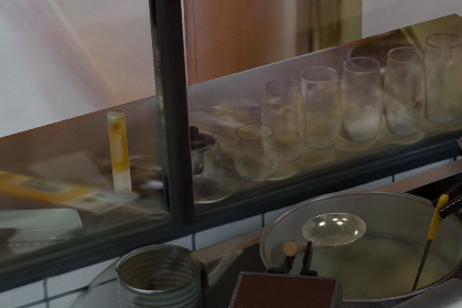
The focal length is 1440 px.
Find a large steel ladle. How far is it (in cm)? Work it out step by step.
Location: (344, 235)
Edges: (302, 232), (364, 232)
Size in the image = 364 - 302 = 62 px
Physical size: about 10.8 cm
Depth = focal length * physical size / size in the image = 1440 * 10.8 / 62 = 250.8 cm
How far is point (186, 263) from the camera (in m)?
2.690
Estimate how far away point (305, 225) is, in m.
2.491
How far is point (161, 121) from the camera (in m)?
2.625
